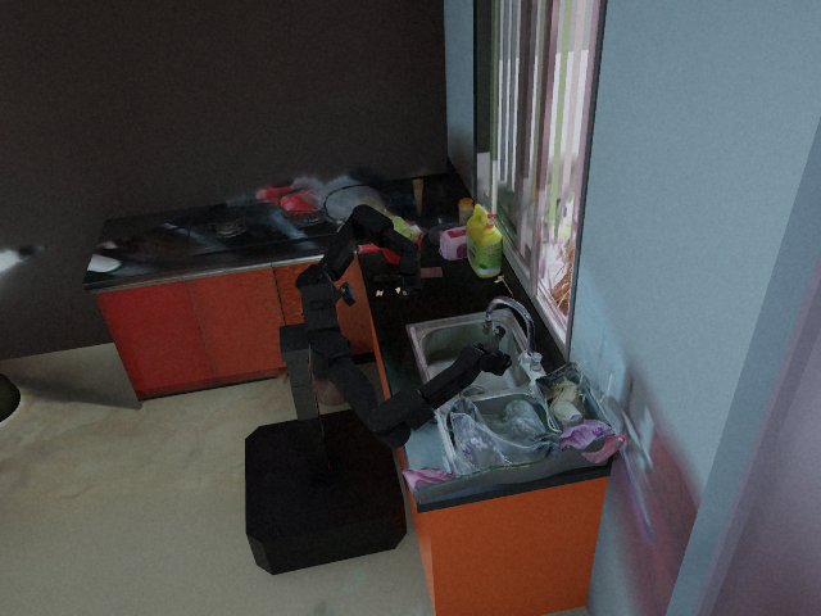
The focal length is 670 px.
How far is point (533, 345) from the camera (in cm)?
224.5
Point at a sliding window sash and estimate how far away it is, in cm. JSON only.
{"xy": [512, 205], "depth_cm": 261.4}
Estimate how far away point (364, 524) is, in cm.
254.2
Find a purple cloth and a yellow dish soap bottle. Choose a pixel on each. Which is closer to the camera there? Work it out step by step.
Purple cloth: pixel (588, 430), depth: about 194.0 cm
Yellow dish soap bottle: pixel (490, 238), depth: about 271.1 cm
Comparison: 194.0 < 271.1
Answer: purple cloth
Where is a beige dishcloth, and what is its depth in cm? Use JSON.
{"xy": [566, 389], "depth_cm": 204.3}
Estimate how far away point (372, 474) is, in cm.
271.3
